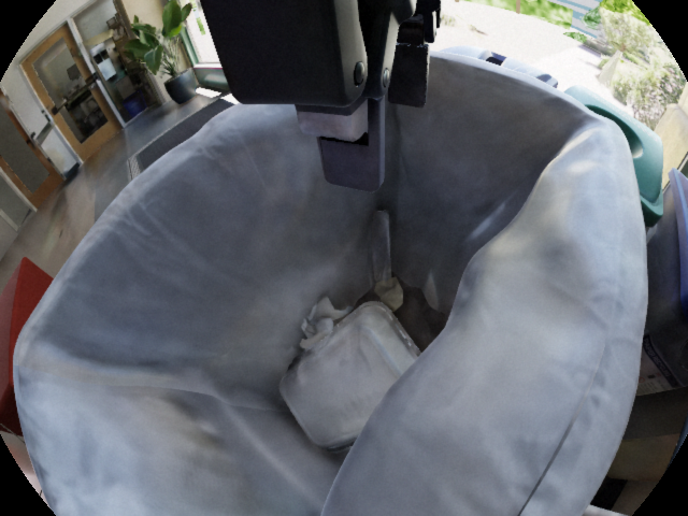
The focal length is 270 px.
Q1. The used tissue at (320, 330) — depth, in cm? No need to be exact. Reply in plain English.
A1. The camera is 37 cm from the used tissue at (320, 330).

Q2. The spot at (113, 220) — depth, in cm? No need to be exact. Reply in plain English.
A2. The camera is 13 cm from the spot at (113, 220).

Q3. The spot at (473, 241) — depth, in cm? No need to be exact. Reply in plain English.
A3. The camera is 26 cm from the spot at (473, 241).

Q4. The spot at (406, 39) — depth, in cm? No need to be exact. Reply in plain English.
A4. The camera is 10 cm from the spot at (406, 39).

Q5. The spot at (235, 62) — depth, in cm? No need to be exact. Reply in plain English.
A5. The camera is 4 cm from the spot at (235, 62).

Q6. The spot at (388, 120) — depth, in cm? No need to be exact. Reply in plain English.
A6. The camera is 27 cm from the spot at (388, 120).

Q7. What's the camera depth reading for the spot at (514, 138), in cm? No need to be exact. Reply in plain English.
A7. 19 cm from the camera.

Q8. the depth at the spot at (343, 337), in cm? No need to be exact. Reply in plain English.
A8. Maybe 32 cm.

